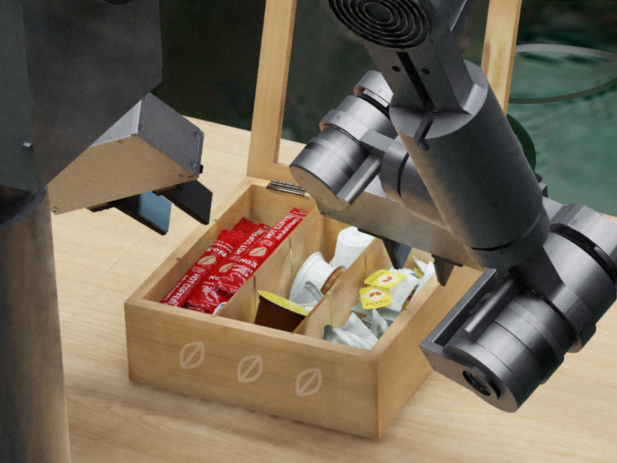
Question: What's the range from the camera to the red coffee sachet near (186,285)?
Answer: In this image, the depth of the red coffee sachet near (186,285) is roughly 9.0 ft.

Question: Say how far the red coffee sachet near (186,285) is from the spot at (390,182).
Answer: The 3D distance between the red coffee sachet near (186,285) and the spot at (390,182) comes to 1.4 ft.

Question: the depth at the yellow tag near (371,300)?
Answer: From the lens, the yellow tag near (371,300) is about 9.0 ft away.

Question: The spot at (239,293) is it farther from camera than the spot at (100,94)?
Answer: yes

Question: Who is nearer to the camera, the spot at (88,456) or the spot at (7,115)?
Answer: Looking at the spot at (88,456) and the spot at (7,115), what sits nearer the lens is the spot at (7,115).

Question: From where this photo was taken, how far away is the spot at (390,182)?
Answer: In this image, the depth of the spot at (390,182) is roughly 7.7 ft.

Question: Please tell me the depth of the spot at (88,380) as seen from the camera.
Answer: The scene depth at the spot at (88,380) is 9.0 ft.

